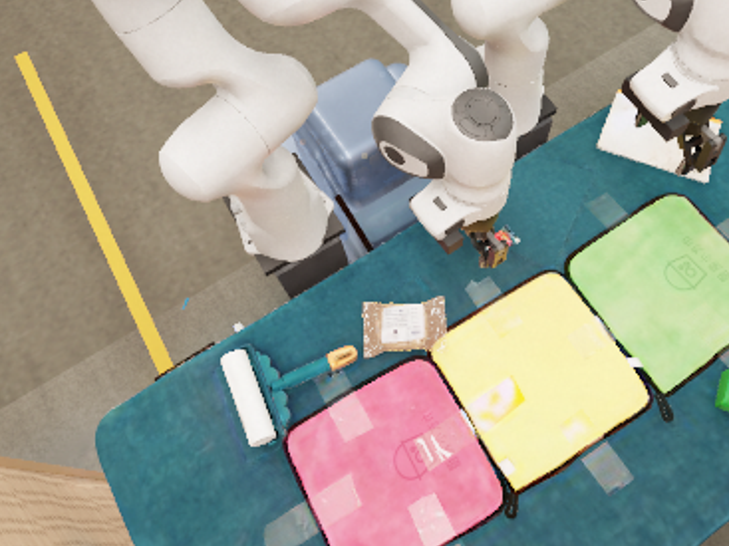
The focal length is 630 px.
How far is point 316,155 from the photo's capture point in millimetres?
1354

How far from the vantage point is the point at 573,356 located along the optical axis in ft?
3.54

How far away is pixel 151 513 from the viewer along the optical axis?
1068 mm

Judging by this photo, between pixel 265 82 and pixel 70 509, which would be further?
pixel 70 509

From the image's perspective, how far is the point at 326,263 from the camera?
4.151 ft

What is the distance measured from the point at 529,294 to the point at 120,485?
76.6 cm

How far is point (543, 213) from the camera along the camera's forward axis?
1.19 metres

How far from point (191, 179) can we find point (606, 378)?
0.74 meters

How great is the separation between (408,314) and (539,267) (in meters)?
0.27

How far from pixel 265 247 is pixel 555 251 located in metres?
0.54

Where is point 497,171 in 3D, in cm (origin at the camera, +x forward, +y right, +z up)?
(72.2, 15.6, 11.8)

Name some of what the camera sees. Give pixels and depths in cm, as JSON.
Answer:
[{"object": "yellow towel", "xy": [543, 390], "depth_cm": 106.5}, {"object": "pink towel", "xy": [420, 463], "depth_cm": 104.5}, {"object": "green towel", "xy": [656, 318], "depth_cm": 108.8}, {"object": "clear bagged package", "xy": [386, 336], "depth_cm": 108.8}]

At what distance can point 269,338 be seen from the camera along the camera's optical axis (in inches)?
45.47

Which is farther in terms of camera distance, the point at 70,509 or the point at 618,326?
the point at 70,509

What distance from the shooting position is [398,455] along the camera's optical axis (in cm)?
105.4

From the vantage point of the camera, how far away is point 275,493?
105.7cm

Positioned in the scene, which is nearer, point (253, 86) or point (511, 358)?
point (253, 86)

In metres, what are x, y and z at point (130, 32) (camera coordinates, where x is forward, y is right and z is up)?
(0.755, -0.274, 0.284)
